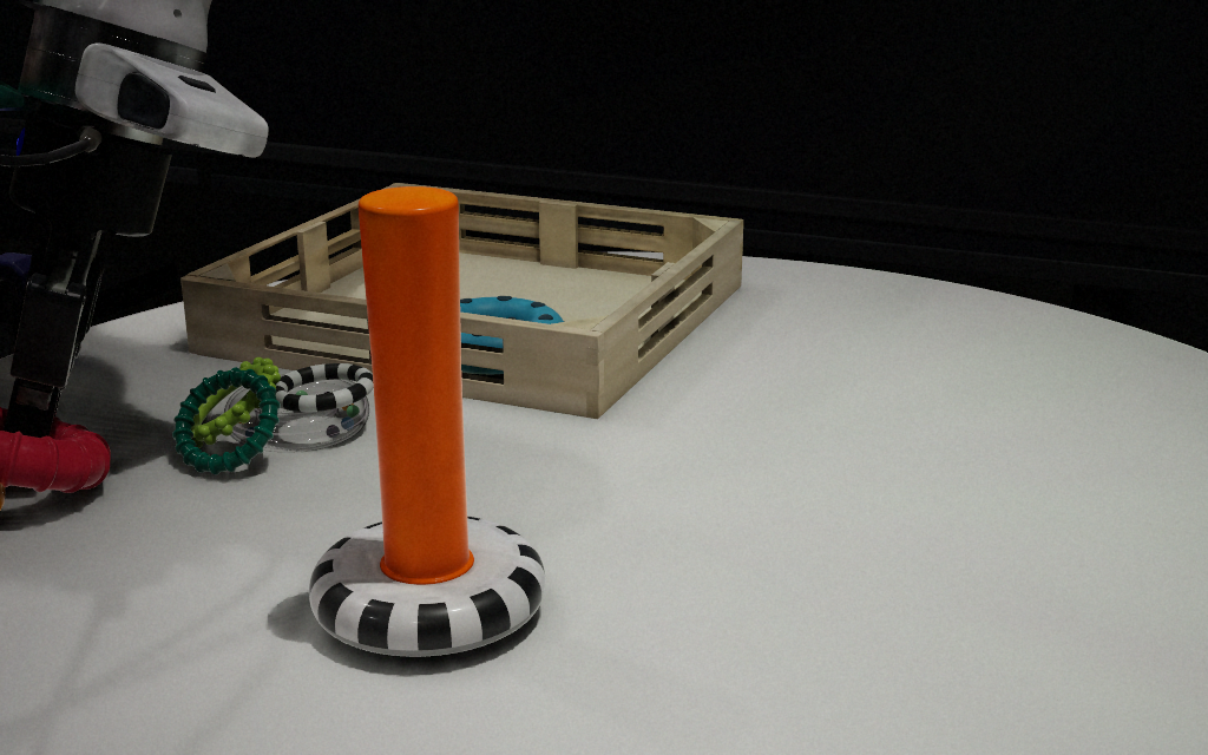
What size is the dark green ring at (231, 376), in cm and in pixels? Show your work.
True span ≈ 6.1 cm
Edge pixels: (182, 457), (269, 384)
Apparent span = √((269 − 182)² + (457 − 384)²) = 114 px
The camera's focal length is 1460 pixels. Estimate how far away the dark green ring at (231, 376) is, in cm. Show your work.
Depth = focal length × true span / apparent span = 1460 × 6.1 / 114 = 78.1 cm
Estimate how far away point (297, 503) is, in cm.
76.8
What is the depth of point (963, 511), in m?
0.76
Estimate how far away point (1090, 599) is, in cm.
67.4
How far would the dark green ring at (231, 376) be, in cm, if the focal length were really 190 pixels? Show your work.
Depth = focal length × true span / apparent span = 190 × 6.1 / 114 = 10.2 cm
